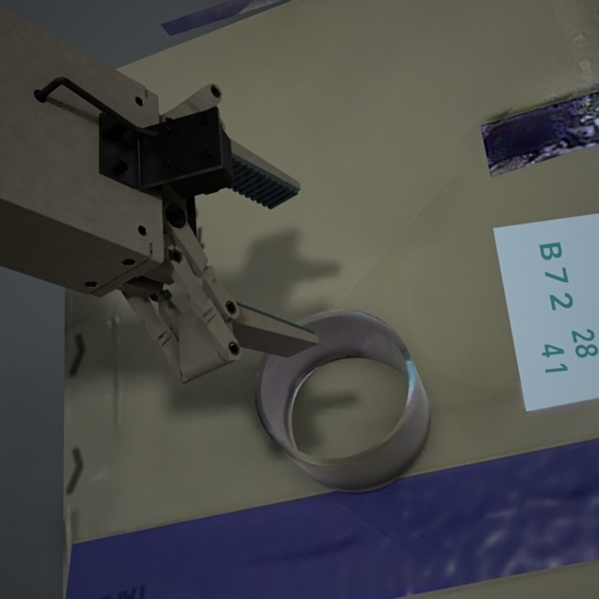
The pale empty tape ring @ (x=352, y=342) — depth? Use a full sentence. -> The z-distance from the camera to the pale empty tape ring @ (x=352, y=342) is 52.1 cm.
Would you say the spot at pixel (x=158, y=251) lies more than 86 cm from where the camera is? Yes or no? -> No.
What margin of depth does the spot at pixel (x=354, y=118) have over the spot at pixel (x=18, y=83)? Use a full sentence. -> The depth of the spot at pixel (x=354, y=118) exceeds that of the spot at pixel (x=18, y=83) by 28.0 cm.
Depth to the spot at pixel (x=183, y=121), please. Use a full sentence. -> In this image, the depth of the spot at pixel (x=183, y=121) is roughly 35.8 cm.
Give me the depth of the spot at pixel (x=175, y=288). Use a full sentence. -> The distance from the camera to the spot at pixel (x=175, y=288) comes out to 59.4 cm.
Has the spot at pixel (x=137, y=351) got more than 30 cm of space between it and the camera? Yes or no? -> Yes.
